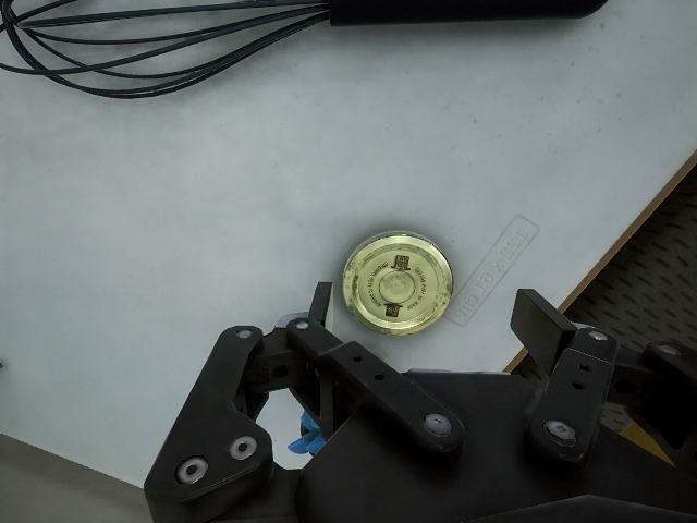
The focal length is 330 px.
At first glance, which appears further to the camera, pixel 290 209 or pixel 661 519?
pixel 290 209

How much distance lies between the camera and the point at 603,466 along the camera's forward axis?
0.07 metres

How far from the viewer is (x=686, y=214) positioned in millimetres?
250

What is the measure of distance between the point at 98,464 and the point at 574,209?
1.292 feet

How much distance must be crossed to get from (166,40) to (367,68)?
10.2 centimetres

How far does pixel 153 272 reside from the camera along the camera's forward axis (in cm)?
21.0

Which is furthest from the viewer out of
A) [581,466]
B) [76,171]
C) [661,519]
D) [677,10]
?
[76,171]

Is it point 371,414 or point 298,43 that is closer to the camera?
point 371,414

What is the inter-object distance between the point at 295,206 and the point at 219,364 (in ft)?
0.38

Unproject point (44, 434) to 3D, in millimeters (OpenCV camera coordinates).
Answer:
(-240, 136, 260)

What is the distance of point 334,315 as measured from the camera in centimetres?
21.5

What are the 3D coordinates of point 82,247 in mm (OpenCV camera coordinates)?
(-166, -8, 205)

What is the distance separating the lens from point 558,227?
191 millimetres

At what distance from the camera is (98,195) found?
194mm

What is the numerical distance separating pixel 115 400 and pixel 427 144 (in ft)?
0.92

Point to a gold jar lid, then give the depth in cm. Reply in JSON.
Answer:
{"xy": [394, 295], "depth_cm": 19.7}

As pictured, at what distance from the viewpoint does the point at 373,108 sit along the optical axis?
6.82 inches

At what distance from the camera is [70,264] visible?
21.0 centimetres

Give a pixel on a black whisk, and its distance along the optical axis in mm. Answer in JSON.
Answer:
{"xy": [534, 10], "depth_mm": 141}
